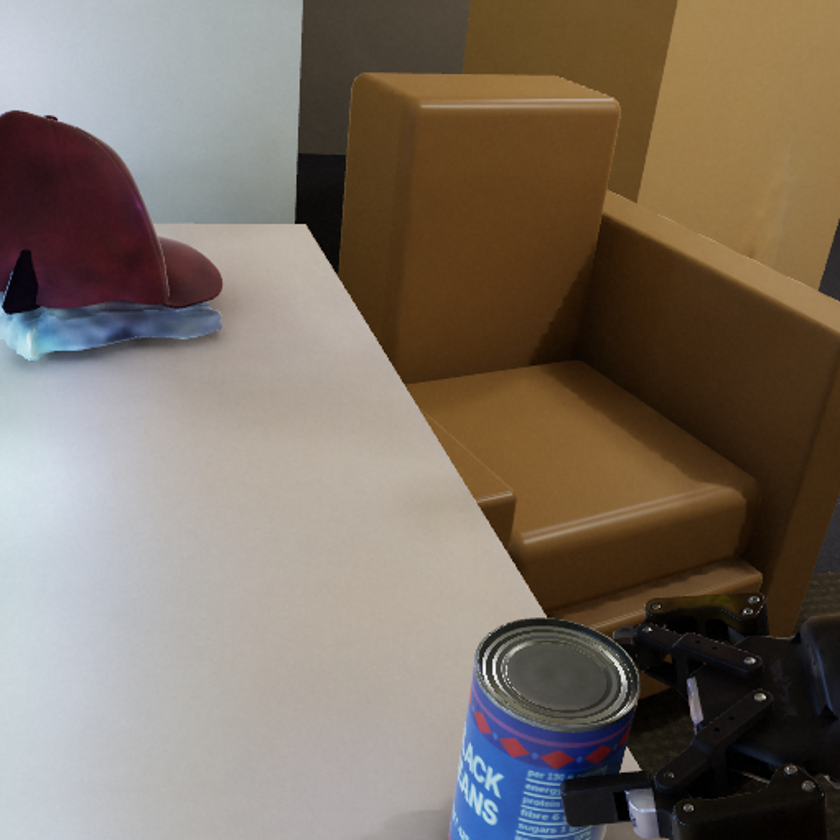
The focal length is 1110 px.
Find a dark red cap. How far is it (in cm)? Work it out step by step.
Location: (76, 221)
Edges: (85, 131), (91, 304)
Span in pixels = √((91 − 85)² + (304 − 131)²) = 173 px
True span ≈ 14.6 cm
Distance from the camera = focal length × true span ÷ span in pixels = 1110 × 14.6 ÷ 173 = 93.7 cm
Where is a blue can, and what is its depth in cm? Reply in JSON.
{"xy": [559, 705], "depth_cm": 47.3}
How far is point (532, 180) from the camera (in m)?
1.751
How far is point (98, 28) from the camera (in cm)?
116.2
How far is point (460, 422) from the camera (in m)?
1.695
